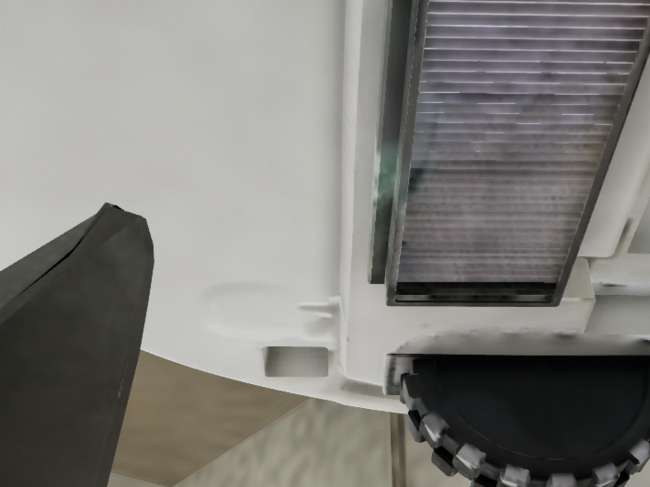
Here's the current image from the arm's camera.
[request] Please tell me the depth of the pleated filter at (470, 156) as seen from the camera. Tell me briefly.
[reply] Roughly 21.1 centimeters from the viewpoint.
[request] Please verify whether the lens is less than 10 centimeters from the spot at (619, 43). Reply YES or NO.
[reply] NO
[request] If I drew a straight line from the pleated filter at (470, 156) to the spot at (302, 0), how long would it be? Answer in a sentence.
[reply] The distance is about 4.3 centimeters.
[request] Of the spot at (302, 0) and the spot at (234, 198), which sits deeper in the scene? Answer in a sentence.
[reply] The spot at (234, 198), it's more distant.
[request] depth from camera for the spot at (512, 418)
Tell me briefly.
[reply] 28.9 centimeters, roughly.
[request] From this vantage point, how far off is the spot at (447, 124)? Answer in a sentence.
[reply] The camera is 20.4 centimeters from the spot at (447, 124).
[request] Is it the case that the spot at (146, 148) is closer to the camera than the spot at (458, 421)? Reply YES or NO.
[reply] YES
